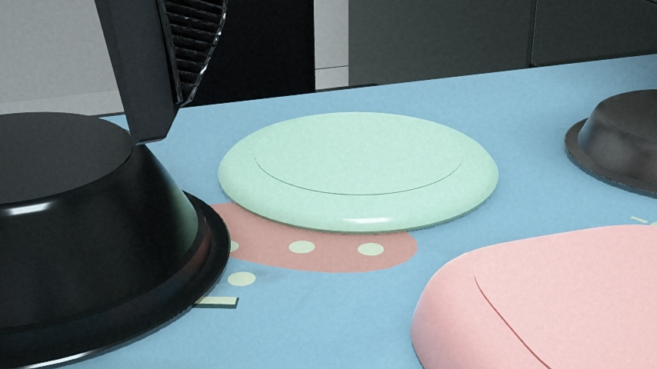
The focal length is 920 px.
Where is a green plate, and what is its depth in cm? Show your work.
Location: (369, 180)
Endpoints: (217, 173), (498, 173)
Size in the image = 498 − 217 = 281 px
Actual size ≈ 13.4 cm
Depth = focal length × actual size ÷ size in the image = 920 × 13.4 ÷ 281 = 43.9 cm
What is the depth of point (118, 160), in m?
0.348
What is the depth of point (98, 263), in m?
0.324
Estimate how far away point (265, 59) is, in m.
0.808
